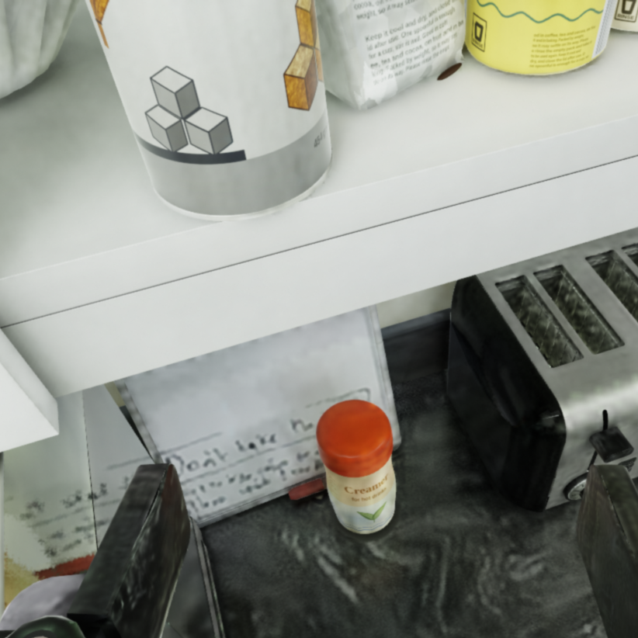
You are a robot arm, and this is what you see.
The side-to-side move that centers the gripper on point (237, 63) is 48 millimeters left.
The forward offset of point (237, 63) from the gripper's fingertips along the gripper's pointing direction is 121 millimeters.
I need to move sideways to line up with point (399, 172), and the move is 6 millimeters right.
